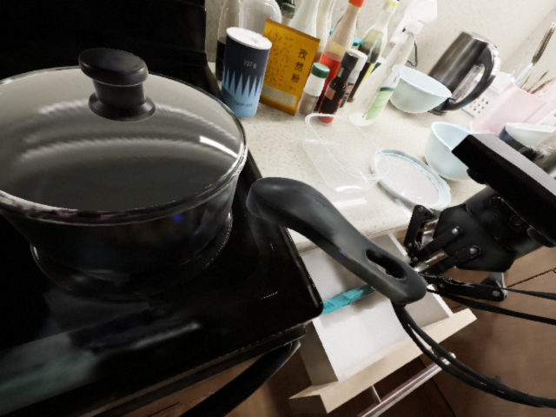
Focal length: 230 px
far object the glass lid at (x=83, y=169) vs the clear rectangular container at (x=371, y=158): clear rectangular container
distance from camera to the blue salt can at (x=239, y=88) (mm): 472
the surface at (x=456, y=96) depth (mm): 854
